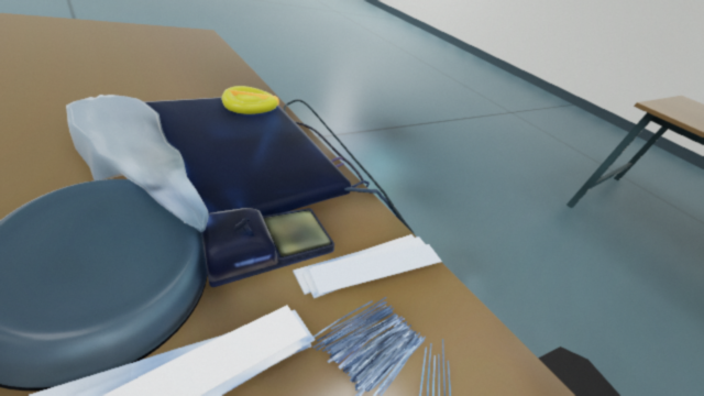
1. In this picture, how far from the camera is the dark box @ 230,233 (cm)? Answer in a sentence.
That's 34.3 cm.
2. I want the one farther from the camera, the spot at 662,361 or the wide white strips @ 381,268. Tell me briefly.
The spot at 662,361.
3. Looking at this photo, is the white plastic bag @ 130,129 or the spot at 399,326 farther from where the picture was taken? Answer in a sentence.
The white plastic bag @ 130,129 is further.
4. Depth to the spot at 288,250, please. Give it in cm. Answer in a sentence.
It's 37.9 cm away.
